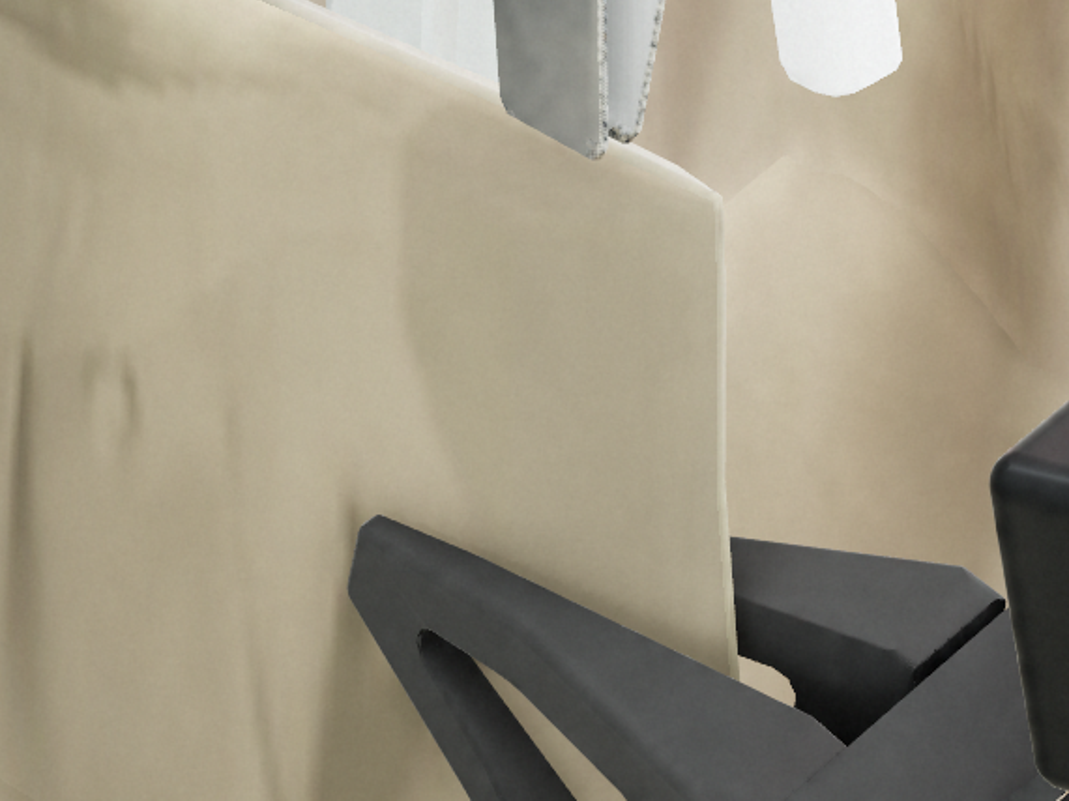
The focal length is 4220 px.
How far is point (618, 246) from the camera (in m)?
0.492
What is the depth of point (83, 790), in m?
0.624
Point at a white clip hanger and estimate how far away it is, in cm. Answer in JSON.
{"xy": [581, 23], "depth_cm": 45.8}
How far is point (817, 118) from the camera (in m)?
1.010
